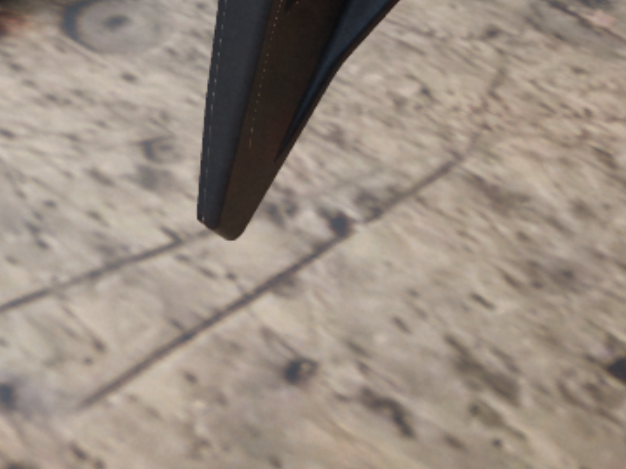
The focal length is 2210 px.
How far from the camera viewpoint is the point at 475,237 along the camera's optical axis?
391 mm

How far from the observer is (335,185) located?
0.400 m

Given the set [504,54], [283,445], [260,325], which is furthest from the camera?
[504,54]

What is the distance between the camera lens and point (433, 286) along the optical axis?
37.9 centimetres

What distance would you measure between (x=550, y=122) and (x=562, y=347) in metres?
0.067

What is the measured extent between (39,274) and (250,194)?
0.085m

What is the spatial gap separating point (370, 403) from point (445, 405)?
1.2 cm

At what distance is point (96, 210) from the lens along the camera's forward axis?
1.275 feet

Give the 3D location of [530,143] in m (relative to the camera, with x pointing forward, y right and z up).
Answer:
(0.416, 0.041, 0.017)

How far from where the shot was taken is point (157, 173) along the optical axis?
399 millimetres

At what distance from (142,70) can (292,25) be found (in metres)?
0.142

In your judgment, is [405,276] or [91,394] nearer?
[91,394]

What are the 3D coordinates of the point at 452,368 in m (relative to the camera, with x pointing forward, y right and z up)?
(0.363, 0.023, -0.022)

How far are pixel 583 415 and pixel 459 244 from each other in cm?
4.6

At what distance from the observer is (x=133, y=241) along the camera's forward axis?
0.382 metres

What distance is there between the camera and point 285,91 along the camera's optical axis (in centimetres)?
29.4

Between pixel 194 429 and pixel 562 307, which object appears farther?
pixel 562 307

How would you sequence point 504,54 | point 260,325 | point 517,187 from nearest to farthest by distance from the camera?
point 260,325, point 517,187, point 504,54

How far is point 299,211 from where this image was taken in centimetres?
39.3

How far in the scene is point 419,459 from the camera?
0.345m

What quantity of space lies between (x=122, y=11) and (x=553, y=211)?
3.95 inches

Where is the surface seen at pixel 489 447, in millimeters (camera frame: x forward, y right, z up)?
(348, 28, -33)

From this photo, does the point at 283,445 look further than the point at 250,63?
Yes
